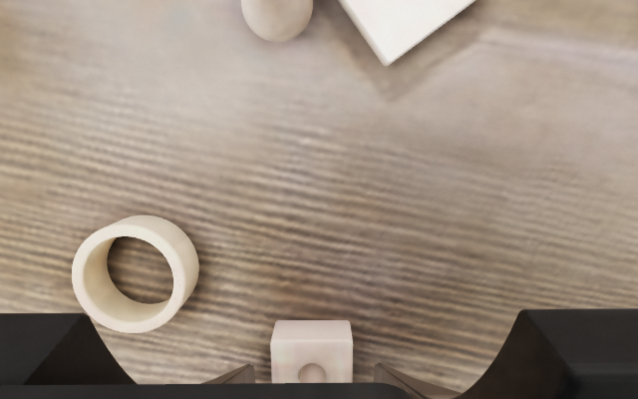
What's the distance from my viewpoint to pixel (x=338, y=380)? approx. 14.1cm
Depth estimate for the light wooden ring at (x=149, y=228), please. approx. 13.2cm
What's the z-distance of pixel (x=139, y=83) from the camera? approx. 13.9cm
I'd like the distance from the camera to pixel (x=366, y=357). approx. 15.7cm
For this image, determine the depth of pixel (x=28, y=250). approx. 15.0cm
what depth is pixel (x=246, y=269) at approx. 15.1cm
